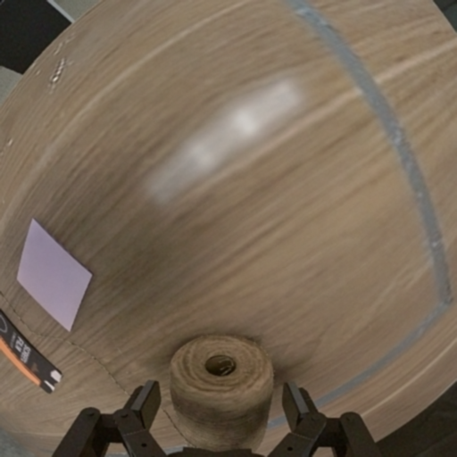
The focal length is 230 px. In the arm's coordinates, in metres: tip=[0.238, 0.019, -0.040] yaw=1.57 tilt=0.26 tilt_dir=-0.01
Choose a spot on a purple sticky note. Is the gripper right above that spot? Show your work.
Purple sticky note: pixel (44, 253)
Spot straight below the gripper: (221, 377)
Error right in the picture ≈ -0.153 m
Error up in the picture ≈ 0.086 m
Picture right, in the arm's axes = (cos(yaw), sin(yaw)) = (cos(1.57), sin(1.57)) = (0.001, 1.000)
Picture up, in the arm's axes = (-sin(yaw), cos(yaw)) = (-1.000, 0.001)
Move = error right · picture right + error up · picture up = -0.153 · (0.001, 1.000) + 0.086 · (-1.000, 0.001) = (-0.086, -0.153) m
Target = tip + move = (0.238, 0.019) + (-0.086, -0.153) = (0.152, -0.134) m
Length of the move = √((-0.086)² + (-0.153)²) = 0.176 m
Lined up (within 0.02 m)? 0.176 ≥ 0.02, so no
